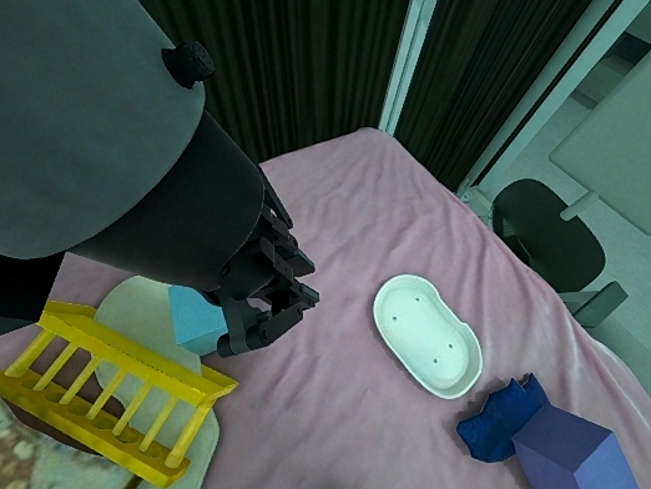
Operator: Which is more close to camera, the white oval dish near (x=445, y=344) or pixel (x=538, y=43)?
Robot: white oval dish near (x=445, y=344)
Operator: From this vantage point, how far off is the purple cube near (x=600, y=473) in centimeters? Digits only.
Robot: 23.5
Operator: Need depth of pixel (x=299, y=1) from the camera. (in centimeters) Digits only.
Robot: 57.5
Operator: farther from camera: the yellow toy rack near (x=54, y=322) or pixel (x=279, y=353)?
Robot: pixel (x=279, y=353)
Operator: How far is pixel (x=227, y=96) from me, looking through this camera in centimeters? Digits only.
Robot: 77.4
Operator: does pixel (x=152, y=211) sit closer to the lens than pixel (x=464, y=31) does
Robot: yep
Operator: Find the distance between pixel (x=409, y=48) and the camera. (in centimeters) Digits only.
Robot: 62.8
